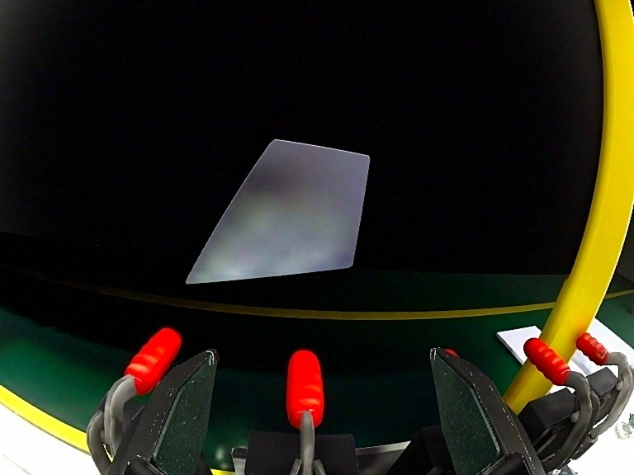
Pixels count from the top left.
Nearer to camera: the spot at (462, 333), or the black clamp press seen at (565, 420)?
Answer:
The black clamp press seen at (565, 420)
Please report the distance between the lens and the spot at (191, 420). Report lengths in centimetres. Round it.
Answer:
About 7 centimetres
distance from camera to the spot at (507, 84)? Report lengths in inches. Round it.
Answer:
About 6 inches
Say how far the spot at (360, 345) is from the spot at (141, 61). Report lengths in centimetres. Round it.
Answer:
About 61 centimetres
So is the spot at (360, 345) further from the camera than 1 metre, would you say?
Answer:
No
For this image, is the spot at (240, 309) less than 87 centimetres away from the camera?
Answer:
Yes
